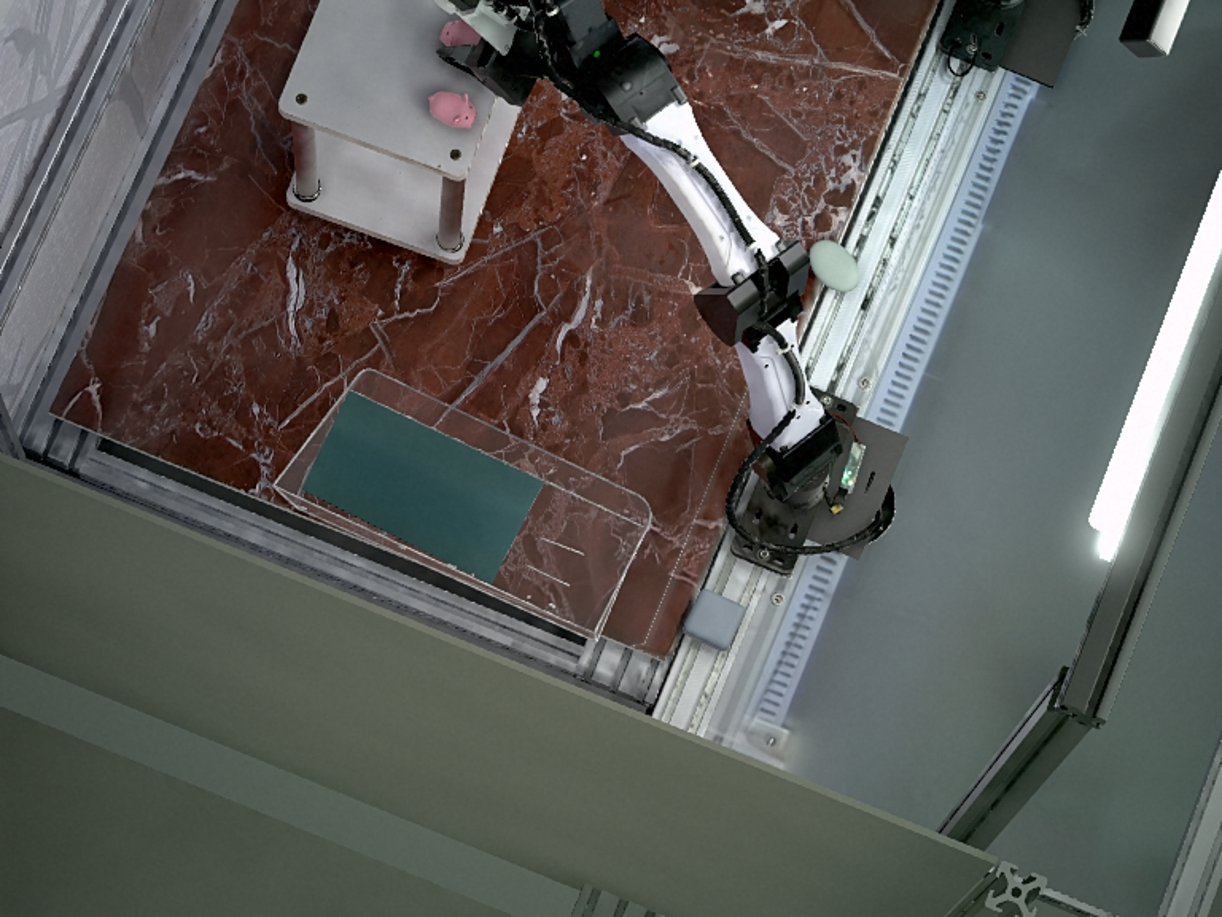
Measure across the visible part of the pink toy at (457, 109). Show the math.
Real span ≈ 4.7 cm
Opposite edges: (429, 107), (476, 112)
Span in pixels = √((476 − 429)² + (112 − 107)²) = 47 px
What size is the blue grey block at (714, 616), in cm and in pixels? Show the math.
Real span ≈ 5.3 cm
Opposite edges: (703, 642), (724, 597)
Span in pixels = √((724 − 703)² + (642 − 597)²) = 50 px
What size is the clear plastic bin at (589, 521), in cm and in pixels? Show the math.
Real span ≈ 32.9 cm
Opposite edges: (314, 429), (626, 570)
Span in pixels = √((626 − 314)² + (570 − 429)²) = 342 px
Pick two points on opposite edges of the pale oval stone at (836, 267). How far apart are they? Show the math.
Real span ≈ 6.6 cm
Opposite edges: (813, 244), (855, 287)
Span in pixels = √((855 − 813)² + (287 − 244)²) = 60 px
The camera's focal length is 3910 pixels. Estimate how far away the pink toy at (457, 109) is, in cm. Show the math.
Depth = focal length × real span ÷ span in pixels = 3910 × 4.7 ÷ 47 = 391.0 cm
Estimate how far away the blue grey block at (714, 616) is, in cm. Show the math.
Depth = focal length × real span ÷ span in pixels = 3910 × 5.3 ÷ 50 = 414.5 cm
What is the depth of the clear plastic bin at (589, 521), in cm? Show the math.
Depth = focal length × real span ÷ span in pixels = 3910 × 32.9 ÷ 342 = 376.1 cm
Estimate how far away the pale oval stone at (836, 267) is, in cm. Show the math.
Depth = focal length × real span ÷ span in pixels = 3910 × 6.6 ÷ 60 = 430.1 cm
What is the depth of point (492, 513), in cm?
375.1
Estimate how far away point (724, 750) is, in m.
3.147
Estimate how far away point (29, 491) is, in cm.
324.6
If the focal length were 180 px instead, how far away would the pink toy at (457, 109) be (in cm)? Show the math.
Depth = focal length × real span ÷ span in pixels = 180 × 4.7 ÷ 47 = 18.0 cm
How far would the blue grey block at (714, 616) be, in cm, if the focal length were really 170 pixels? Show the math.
Depth = focal length × real span ÷ span in pixels = 170 × 5.3 ÷ 50 = 18.0 cm
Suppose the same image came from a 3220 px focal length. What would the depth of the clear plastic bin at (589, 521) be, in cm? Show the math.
Depth = focal length × real span ÷ span in pixels = 3220 × 32.9 ÷ 342 = 309.8 cm
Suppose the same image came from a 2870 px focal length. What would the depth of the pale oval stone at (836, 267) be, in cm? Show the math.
Depth = focal length × real span ÷ span in pixels = 2870 × 6.6 ÷ 60 = 315.7 cm
